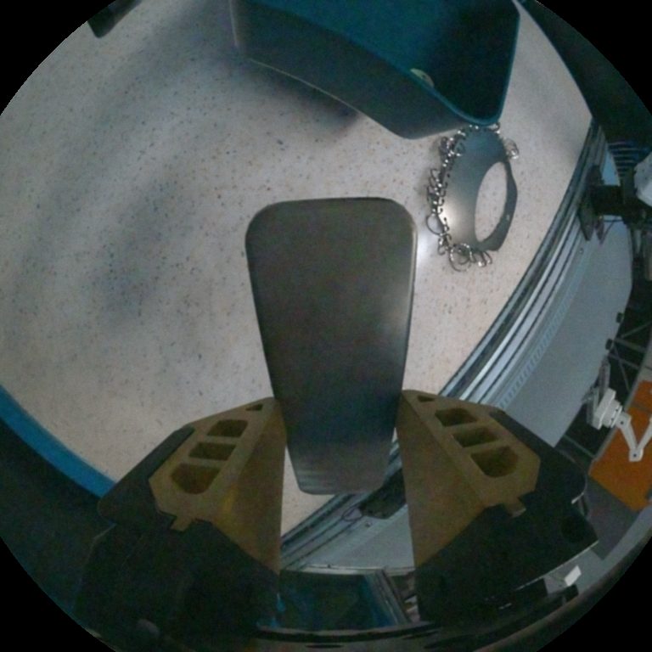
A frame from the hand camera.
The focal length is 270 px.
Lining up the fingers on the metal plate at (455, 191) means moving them 0.12 m right and 0.08 m up.
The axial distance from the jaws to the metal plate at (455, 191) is 0.18 m.
